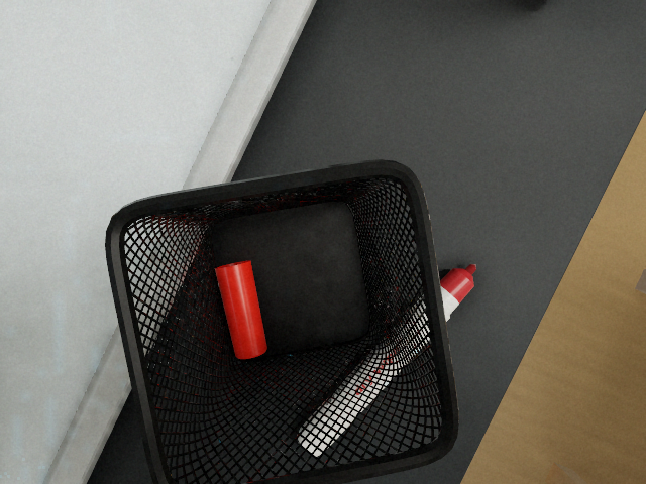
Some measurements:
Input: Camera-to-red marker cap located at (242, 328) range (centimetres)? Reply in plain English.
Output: Looking through the camera, the red marker cap located at (242, 328) is about 20.0 centimetres away.
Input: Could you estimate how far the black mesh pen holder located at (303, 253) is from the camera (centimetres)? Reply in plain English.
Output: The black mesh pen holder located at (303, 253) lies at roughly 21.6 centimetres from the camera.
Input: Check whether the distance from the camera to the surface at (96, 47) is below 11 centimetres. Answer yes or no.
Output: no
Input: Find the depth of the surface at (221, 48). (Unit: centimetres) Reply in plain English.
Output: The range from the camera to the surface at (221, 48) is 20.1 centimetres.
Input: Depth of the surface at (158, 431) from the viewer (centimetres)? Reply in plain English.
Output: Relative to the camera, the surface at (158, 431) sits at a depth of 11.4 centimetres.
